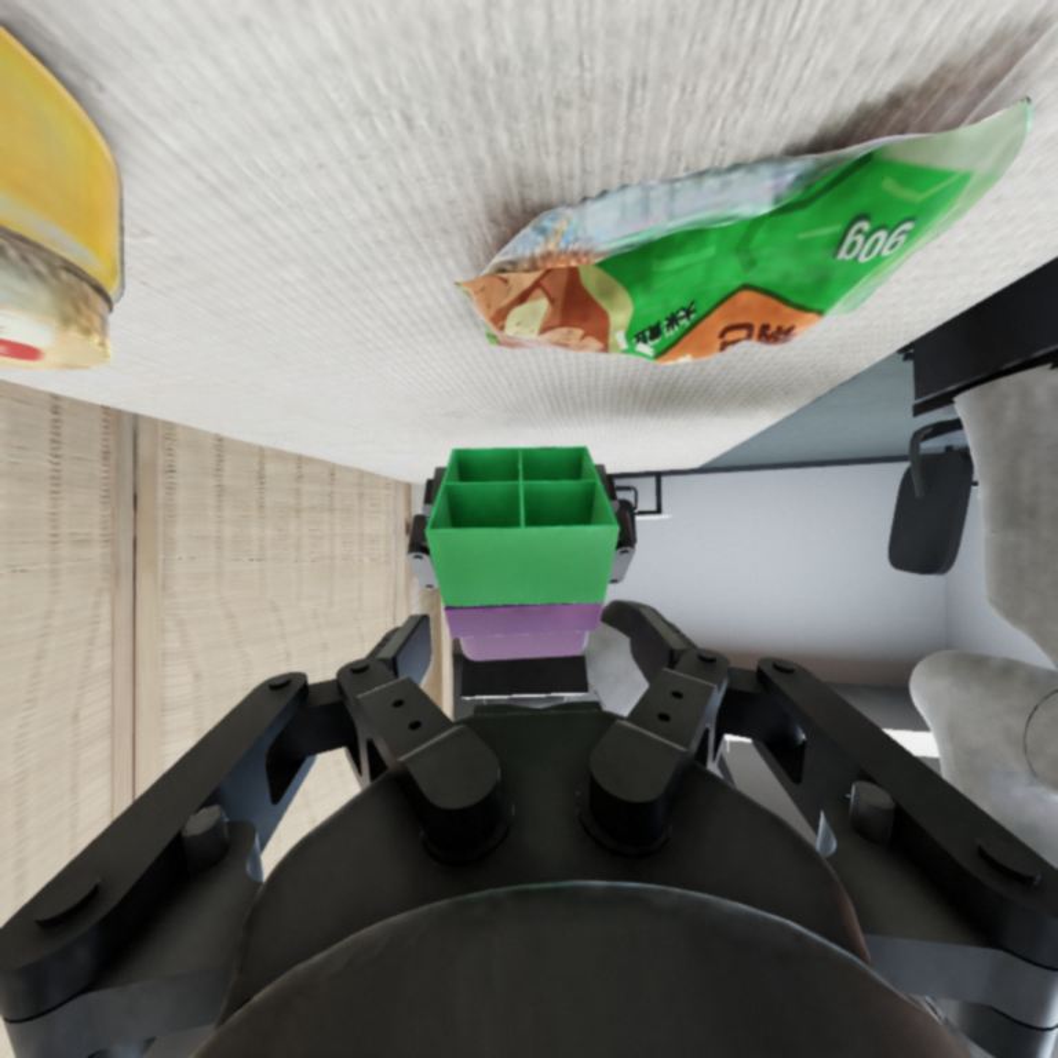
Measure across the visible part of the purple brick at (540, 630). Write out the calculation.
Physical size ≈ 6.2 cm
Edge pixels: (450, 634), (597, 629)
Apparent size = √((597 - 450)² + (634 - 629)²) = 147 px
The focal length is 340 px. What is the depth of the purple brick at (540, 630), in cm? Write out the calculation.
Distance from the camera = focal length × physical size / apparent size = 340 × 6.2 / 147 = 14.3 cm
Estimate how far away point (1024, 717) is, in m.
0.31
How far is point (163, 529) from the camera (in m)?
0.61
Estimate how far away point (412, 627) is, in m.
0.13
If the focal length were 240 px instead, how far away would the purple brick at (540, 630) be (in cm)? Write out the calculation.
Distance from the camera = focal length × physical size / apparent size = 240 × 6.2 / 147 = 10.1 cm
